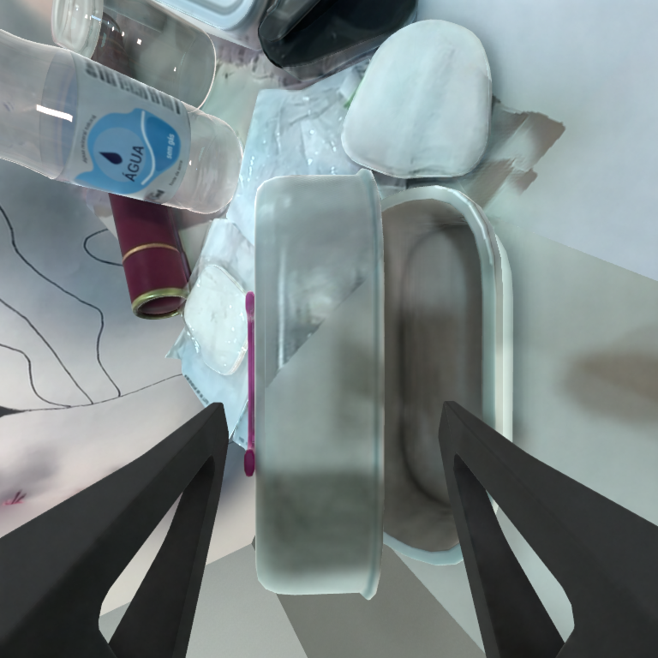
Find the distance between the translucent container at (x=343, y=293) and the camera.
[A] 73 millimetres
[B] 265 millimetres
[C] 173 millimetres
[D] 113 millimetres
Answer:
D
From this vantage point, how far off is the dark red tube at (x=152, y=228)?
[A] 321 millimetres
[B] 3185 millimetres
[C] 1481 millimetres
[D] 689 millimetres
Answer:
A
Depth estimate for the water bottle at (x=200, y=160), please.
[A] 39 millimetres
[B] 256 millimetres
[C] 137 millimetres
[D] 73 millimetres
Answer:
B
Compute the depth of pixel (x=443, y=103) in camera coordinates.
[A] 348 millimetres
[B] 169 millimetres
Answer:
B
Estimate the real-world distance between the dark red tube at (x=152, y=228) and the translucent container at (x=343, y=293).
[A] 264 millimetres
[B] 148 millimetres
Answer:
A
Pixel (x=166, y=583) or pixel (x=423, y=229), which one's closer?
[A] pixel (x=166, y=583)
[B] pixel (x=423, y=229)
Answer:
A
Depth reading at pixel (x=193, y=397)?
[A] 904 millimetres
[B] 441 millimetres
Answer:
A
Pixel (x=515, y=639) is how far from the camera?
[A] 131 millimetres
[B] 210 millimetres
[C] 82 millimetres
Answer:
C
